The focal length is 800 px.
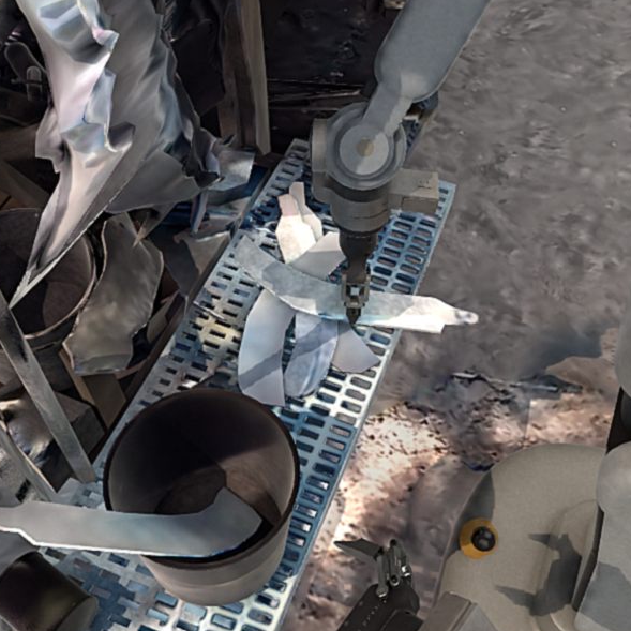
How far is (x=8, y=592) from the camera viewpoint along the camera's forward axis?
83.4 centimetres

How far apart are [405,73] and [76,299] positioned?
1.939 feet

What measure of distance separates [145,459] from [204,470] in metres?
0.113

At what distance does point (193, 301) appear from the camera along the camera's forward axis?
46.93 inches

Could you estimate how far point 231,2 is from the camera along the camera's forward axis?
3.543 feet

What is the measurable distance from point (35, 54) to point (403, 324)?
113.8 centimetres

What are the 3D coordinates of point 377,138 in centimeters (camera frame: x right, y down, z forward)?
(6.5, -18.5, 84.6)

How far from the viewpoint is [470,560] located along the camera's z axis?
1.330 m

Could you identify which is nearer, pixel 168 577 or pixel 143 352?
pixel 168 577

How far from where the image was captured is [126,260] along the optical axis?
1.041 meters

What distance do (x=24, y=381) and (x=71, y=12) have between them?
0.387m

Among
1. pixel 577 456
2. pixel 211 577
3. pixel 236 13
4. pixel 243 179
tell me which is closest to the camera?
pixel 211 577

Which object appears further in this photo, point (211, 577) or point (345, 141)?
point (345, 141)

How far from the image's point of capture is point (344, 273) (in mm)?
1026

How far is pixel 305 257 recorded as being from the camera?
1.196 meters

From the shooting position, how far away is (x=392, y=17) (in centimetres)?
185.4

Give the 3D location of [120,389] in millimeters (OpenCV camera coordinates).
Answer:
(-253, 96, 1031)

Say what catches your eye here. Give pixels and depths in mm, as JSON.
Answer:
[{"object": "bent metal blade", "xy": [329, 298], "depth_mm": 1137}, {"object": "curved grey metal scrap", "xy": [109, 314], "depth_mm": 977}]
